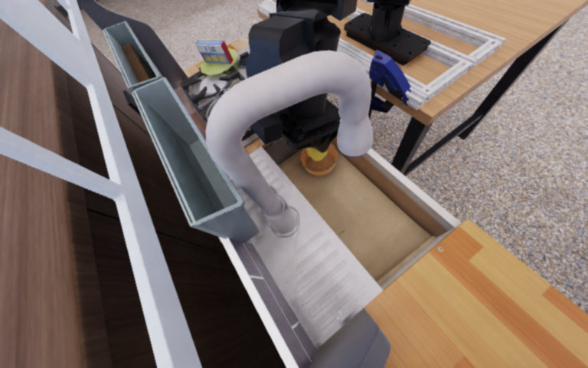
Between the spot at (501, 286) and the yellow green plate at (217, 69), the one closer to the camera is the spot at (501, 286).
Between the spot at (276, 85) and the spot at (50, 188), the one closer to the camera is the spot at (276, 85).
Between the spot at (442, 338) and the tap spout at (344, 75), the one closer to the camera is the tap spout at (344, 75).
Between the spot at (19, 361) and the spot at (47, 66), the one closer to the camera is the spot at (19, 361).
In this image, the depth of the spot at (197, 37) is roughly 175 cm.
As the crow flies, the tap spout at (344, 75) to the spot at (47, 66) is 63 cm.
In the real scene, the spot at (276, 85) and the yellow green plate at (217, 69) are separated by 47 cm, point to point.
